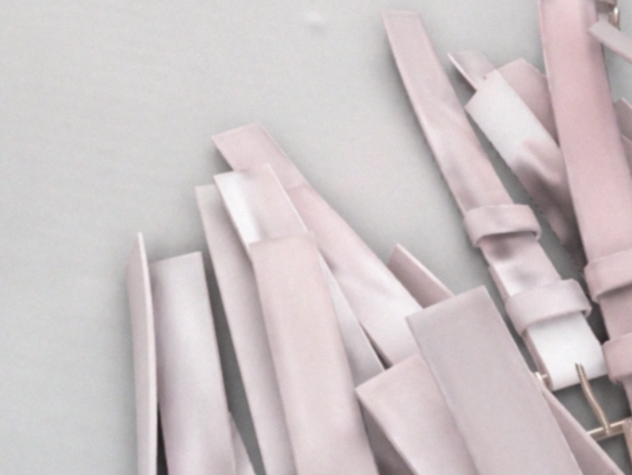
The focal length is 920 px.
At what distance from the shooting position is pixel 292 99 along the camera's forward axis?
1.050 ft

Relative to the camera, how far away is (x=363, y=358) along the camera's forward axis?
0.235 m

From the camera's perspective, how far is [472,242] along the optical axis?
284 millimetres

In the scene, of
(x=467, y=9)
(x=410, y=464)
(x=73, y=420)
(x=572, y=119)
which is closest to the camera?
(x=410, y=464)

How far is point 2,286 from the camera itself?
268 millimetres

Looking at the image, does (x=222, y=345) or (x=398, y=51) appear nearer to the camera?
(x=222, y=345)

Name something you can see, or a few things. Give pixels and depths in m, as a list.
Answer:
- loose pink strap (506, 446): 0.177 m

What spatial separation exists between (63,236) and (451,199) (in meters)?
0.123

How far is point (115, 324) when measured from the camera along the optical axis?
0.264 m

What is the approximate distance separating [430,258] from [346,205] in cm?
3.2

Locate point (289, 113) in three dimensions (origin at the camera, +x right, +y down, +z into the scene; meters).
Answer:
(-0.009, -0.043, 0.316)

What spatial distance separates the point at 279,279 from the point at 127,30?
13.4cm

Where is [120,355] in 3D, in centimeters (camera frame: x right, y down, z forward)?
(-5.5, 3.3, 25.9)

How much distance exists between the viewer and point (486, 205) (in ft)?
0.966

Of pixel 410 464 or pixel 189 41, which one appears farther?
pixel 189 41

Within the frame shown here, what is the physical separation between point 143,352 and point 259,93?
114 mm

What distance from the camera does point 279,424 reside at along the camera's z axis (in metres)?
0.234

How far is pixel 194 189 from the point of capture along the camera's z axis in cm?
28.0
